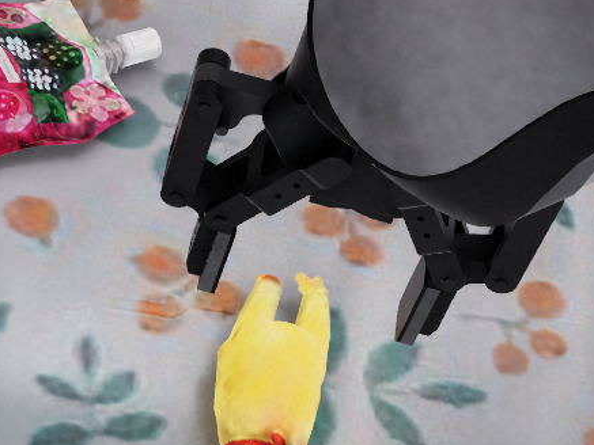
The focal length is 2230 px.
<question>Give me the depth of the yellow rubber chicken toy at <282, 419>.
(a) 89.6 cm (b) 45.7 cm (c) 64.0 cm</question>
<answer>a</answer>
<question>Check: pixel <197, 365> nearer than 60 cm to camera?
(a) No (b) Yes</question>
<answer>a</answer>
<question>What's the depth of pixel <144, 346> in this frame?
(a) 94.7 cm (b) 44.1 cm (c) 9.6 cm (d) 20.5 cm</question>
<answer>a</answer>
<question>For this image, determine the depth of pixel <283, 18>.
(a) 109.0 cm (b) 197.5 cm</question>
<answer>a</answer>
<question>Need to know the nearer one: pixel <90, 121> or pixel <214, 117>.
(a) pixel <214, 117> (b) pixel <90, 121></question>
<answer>a</answer>
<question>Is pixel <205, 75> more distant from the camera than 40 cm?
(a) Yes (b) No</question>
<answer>a</answer>
